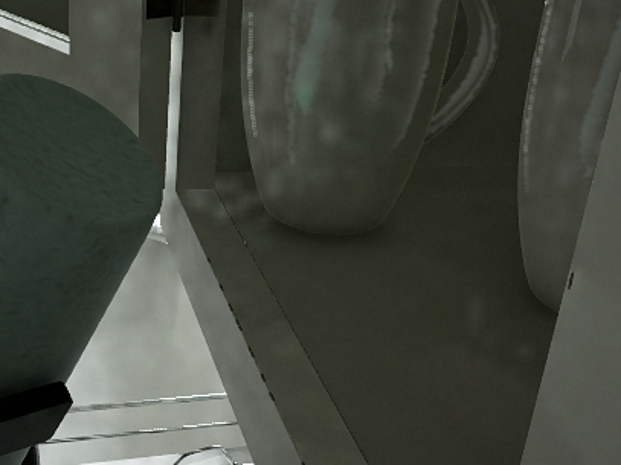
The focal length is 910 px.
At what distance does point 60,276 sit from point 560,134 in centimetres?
20.4

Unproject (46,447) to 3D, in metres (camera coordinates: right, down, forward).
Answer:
(-0.384, 0.313, 1.307)

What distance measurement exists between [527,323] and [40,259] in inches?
8.80

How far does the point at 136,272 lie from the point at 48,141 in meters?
1.345

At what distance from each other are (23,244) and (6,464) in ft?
0.282

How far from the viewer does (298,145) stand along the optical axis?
39.3 centimetres

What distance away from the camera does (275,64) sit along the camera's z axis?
0.381 metres

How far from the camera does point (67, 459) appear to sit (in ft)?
4.230

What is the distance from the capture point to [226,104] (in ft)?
1.521

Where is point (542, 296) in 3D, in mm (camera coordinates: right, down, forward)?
(95, 26, 382)

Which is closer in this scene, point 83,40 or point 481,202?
point 83,40

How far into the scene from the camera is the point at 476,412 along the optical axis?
1.023 feet

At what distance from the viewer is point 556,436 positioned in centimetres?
15.1

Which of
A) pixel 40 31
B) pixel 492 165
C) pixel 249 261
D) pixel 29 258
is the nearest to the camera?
pixel 29 258

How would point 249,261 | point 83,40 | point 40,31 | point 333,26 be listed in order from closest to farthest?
point 333,26
point 249,261
point 83,40
point 40,31

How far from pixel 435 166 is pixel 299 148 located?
14.8 cm

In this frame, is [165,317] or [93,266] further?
[165,317]

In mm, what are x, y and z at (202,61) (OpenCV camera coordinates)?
(-52, -81, 428)

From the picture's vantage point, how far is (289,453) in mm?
290

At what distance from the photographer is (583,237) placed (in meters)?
0.141

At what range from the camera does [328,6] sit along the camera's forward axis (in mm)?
361

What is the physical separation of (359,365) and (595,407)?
192 mm

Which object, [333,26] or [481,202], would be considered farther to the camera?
[481,202]
